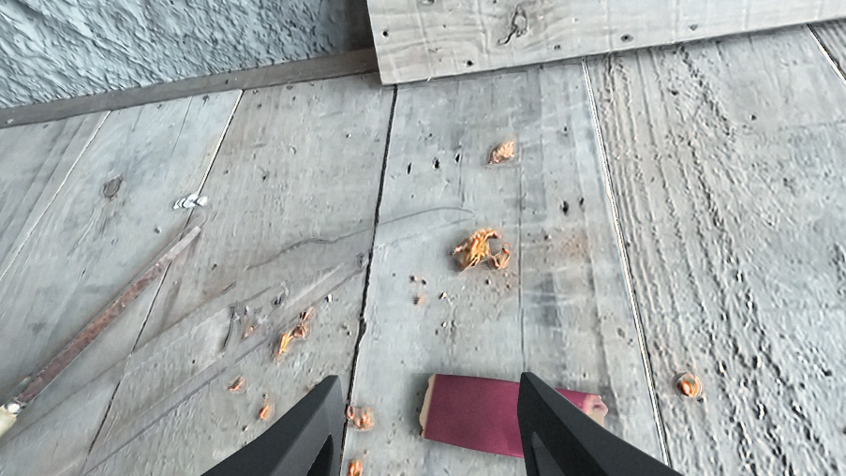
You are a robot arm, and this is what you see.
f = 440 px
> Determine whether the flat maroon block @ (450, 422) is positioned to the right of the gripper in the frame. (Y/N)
Y
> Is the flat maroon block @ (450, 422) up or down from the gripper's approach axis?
down
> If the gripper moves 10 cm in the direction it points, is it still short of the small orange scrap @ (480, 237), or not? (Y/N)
Y
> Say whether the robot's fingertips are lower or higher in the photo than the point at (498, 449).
higher
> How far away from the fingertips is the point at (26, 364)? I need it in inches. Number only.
17.7
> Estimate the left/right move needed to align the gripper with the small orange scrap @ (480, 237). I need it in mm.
right: 46
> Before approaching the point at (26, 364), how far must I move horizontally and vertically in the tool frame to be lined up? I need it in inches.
left: 13.9, then down: 6.7
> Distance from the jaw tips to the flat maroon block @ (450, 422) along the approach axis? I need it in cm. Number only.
11.4
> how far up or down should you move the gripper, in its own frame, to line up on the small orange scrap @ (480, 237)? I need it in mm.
down: 56
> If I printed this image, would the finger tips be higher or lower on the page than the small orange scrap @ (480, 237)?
lower
